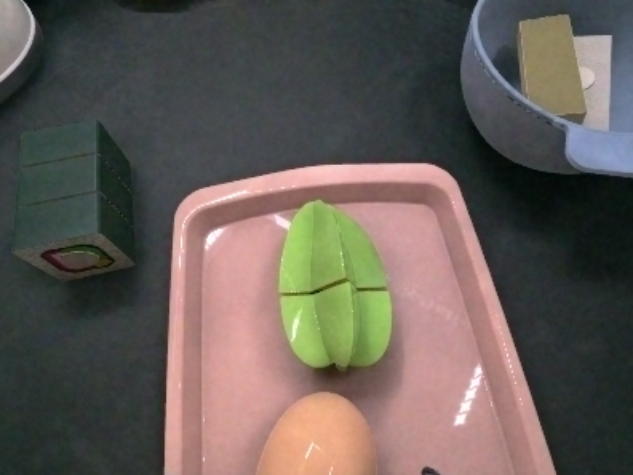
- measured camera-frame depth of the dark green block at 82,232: 0.16 m.
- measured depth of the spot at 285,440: 0.13 m.
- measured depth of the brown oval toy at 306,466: 0.12 m.
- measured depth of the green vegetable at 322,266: 0.15 m.
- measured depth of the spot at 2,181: 0.22 m.
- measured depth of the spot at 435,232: 0.20 m.
